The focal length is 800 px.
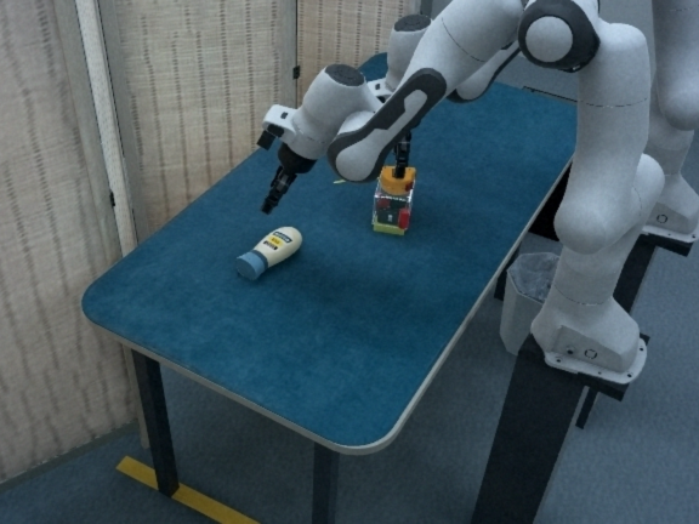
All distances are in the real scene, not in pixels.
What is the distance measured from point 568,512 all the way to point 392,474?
0.477m

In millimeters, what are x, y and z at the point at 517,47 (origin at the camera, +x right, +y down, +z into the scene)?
(316, -403, 1502)

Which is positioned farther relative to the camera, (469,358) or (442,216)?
(469,358)

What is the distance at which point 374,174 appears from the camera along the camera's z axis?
138.0 cm

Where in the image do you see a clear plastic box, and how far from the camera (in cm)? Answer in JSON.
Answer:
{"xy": [396, 216], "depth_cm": 179.3}

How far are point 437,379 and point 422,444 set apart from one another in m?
0.250

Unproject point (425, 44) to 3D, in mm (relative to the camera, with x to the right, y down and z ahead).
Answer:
(122, -351, 1289)

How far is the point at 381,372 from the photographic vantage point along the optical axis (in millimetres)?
1515

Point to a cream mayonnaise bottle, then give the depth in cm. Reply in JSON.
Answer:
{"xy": [288, 243], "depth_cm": 171.8}

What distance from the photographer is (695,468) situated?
88.51 inches

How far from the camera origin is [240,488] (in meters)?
2.133

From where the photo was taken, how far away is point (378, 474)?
7.166ft

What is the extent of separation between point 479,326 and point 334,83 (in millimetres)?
1426

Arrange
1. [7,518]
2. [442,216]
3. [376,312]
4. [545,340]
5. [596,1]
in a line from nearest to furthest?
1. [596,1]
2. [545,340]
3. [376,312]
4. [442,216]
5. [7,518]

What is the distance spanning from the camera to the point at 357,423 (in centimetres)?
142.3

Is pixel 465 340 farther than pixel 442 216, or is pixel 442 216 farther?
pixel 465 340

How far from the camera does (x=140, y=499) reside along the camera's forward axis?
82.49 inches

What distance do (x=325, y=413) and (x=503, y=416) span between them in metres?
0.470

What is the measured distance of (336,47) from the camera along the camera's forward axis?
8.320 ft
